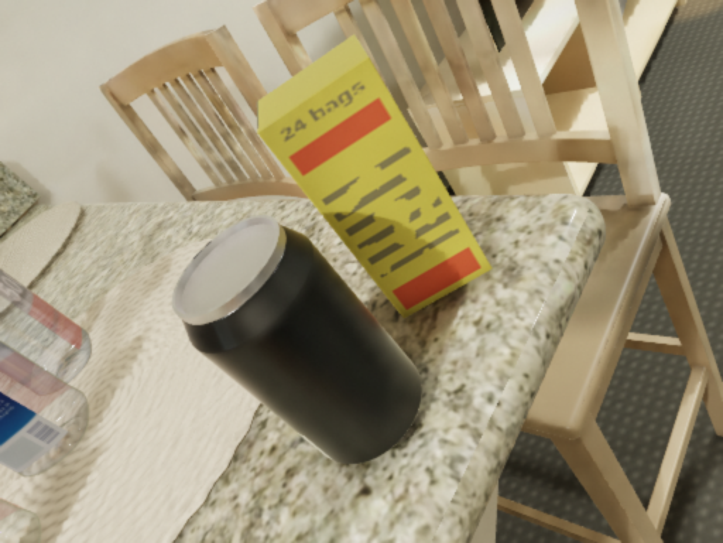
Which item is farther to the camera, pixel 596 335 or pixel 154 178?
pixel 154 178

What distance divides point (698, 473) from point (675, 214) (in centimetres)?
72.4

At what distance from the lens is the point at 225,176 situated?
1.191 m

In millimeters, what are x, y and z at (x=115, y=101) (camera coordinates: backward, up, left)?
(-1153, 356, 515)

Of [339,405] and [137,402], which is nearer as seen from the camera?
[339,405]

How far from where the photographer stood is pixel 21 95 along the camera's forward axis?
115.0 cm

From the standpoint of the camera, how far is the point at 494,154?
2.571 ft

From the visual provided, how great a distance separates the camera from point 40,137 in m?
1.180

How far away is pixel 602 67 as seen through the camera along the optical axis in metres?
0.582

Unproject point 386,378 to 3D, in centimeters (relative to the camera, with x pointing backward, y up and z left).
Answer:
(-25.1, -4.9, -1.1)

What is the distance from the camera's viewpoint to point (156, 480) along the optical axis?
348 mm

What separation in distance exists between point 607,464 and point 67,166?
119.3 cm

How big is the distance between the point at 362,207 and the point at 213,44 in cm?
68.6

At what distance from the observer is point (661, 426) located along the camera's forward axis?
115.8cm

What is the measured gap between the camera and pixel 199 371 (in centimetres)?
40.3

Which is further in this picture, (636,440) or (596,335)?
(636,440)

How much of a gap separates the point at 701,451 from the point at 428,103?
112.9 centimetres
